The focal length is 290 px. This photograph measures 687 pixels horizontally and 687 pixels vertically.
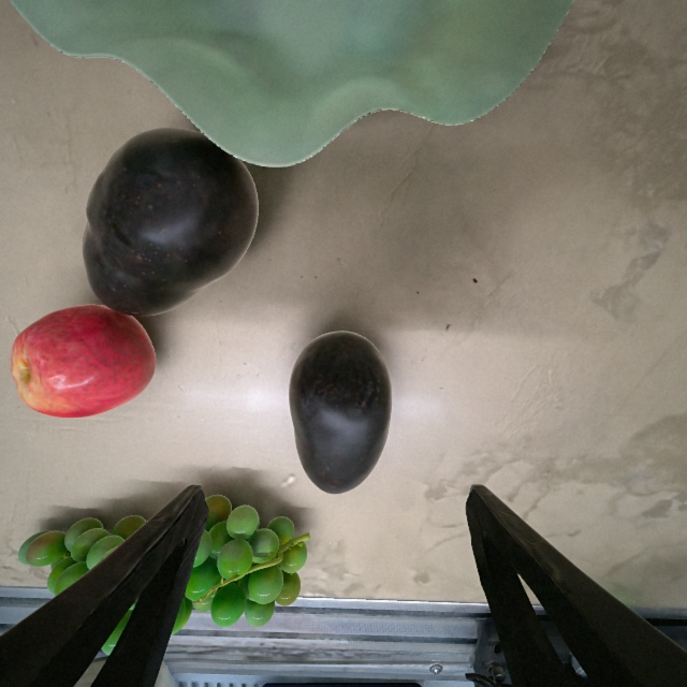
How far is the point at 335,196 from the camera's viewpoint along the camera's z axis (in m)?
0.156

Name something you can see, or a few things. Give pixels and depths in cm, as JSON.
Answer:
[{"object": "black avocado", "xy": [326, 447], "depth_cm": 13.8}, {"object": "red apple", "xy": [82, 345], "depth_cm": 12.8}]

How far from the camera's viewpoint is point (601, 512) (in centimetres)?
21.2

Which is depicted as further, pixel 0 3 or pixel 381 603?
pixel 381 603

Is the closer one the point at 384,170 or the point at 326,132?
the point at 326,132

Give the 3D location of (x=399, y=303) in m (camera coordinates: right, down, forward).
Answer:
(0.034, -0.024, 0.171)

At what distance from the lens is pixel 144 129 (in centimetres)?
14.7

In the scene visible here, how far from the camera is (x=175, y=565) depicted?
0.262 ft

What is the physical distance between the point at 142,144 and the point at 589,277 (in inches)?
9.03

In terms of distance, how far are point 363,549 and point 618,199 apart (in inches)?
11.03

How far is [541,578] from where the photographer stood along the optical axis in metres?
0.062

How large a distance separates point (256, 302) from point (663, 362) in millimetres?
260

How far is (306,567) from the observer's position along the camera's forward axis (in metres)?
0.222

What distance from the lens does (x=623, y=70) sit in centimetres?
14.3

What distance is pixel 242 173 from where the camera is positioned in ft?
0.378

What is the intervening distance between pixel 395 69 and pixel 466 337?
0.140 metres

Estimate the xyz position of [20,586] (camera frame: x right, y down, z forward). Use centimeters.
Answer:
(-25.7, 19.4, 22.8)

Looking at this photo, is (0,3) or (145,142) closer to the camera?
(145,142)
